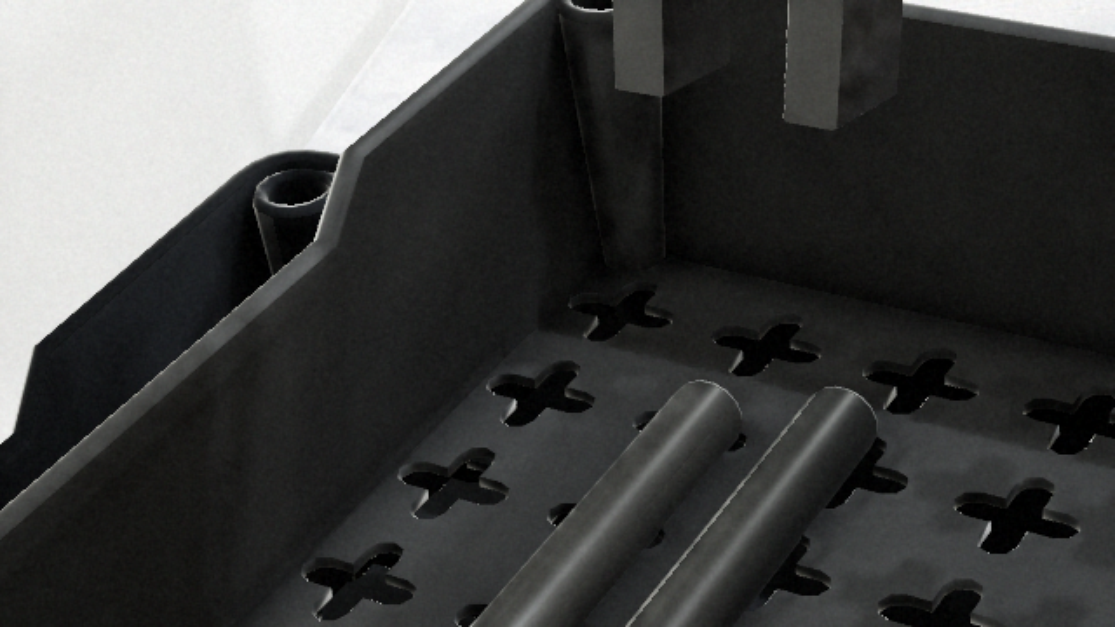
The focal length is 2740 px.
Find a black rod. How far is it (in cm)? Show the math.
Location: (765, 518)
Endpoints: (728, 499), (792, 550)
Size in pixels = sqrt((792 - 728)^2 + (550 - 499)^2) = 82 px
Physical size: about 1.2 cm
Distance = focal length * physical size / size in pixels = 2740 * 1.2 / 82 = 40.1 cm
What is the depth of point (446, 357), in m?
0.44
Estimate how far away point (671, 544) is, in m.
0.41
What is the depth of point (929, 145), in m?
0.44
